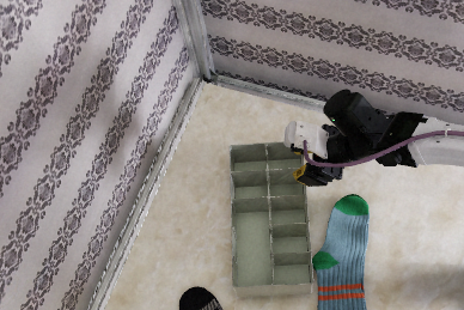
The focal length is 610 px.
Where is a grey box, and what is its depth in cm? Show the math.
Position in the image: (257, 174)
Opposite edges: (266, 142), (273, 295)
Size in pixels = sqrt((273 - 266)^2 + (295 - 142)^2) = 153 px
Actual size: about 32.5 cm
Depth = focal length * actual size / size in pixels = 610 * 32.5 / 153 = 129.6 cm
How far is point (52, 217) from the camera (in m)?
1.049
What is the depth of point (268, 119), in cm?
139.8
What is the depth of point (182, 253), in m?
1.293
